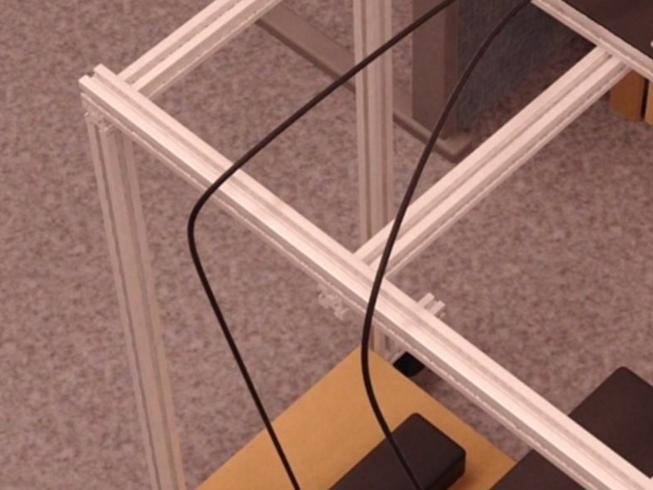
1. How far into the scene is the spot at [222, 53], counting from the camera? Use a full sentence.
The depth at the spot at [222, 53] is 7.6ft.
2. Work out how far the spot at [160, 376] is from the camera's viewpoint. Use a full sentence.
From the viewpoint of this photo, the spot at [160, 376] is 5.6ft away.
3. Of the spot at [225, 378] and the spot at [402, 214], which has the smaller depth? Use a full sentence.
For the spot at [225, 378] versus the spot at [402, 214], closer to the camera is the spot at [402, 214].
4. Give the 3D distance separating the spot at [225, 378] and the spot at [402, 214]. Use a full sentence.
The segment joining the spot at [225, 378] and the spot at [402, 214] has a length of 2.6ft.
